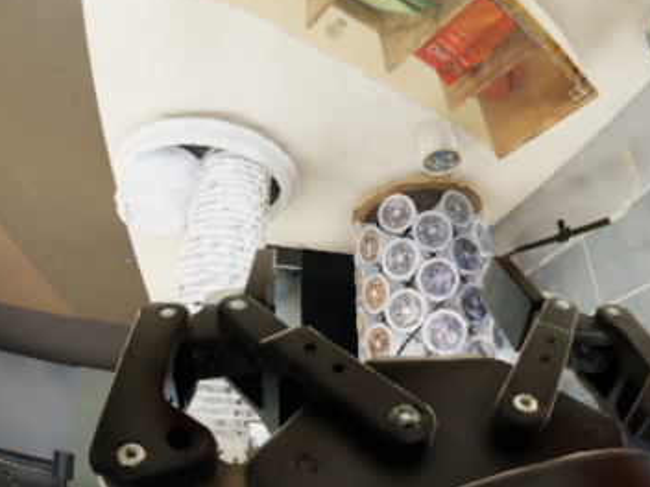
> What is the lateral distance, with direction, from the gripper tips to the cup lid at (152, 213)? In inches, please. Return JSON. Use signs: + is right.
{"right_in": -8.1}
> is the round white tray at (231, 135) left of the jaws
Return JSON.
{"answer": true}
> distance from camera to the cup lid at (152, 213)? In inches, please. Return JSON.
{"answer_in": 17.7}
